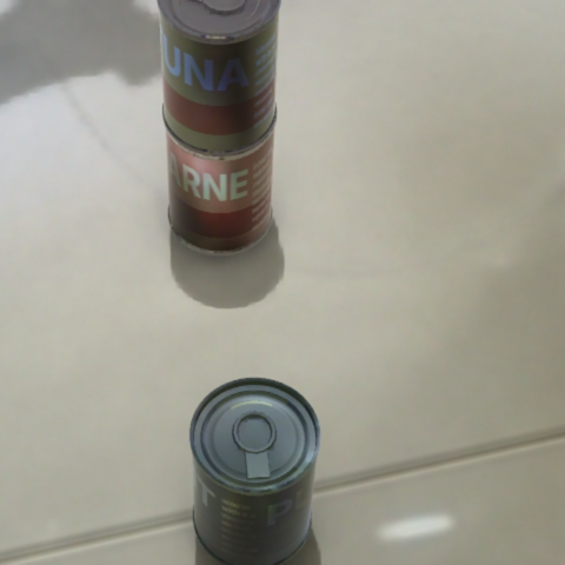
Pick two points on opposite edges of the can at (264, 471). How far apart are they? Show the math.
Actual size ≈ 5.0 cm
Endpoints: (193, 471), (315, 471)
Size in pixels = 315 − 193 = 122 px
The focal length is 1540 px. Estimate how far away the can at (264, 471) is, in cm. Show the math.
Depth = focal length × actual size ÷ size in pixels = 1540 × 5.0 ÷ 122 = 63.1 cm
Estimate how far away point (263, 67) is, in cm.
67.5
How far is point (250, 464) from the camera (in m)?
0.63
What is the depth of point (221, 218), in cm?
75.3
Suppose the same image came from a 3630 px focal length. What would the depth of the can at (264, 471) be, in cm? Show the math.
Depth = focal length × actual size ÷ size in pixels = 3630 × 5.0 ÷ 122 = 148.8 cm
